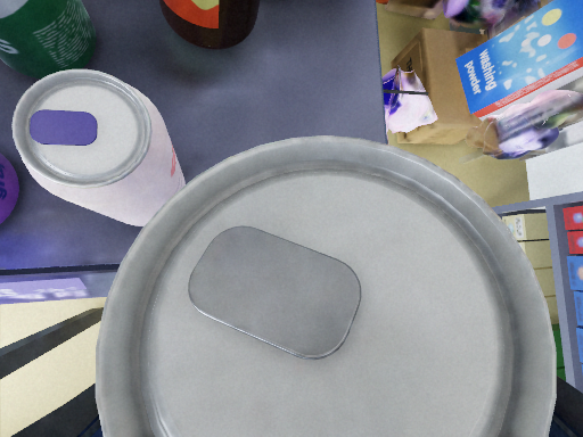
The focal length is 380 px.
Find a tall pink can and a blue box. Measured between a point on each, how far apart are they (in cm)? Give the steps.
Tall pink can: pixel (106, 134), depth ≈ 15.7 cm
Blue box: pixel (538, 56), depth ≈ 134.5 cm
Difference in the image plane ≈ 97.3 cm
Depth difference = 134.5 − 15.7 = 118.8 cm
Straight-line distance = √(difference in the image plane² + depth difference²) = √(97.3² + 118.8²) = 153.6 cm
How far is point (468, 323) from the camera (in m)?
0.05
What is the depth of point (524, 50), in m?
1.37
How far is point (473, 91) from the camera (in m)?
1.54
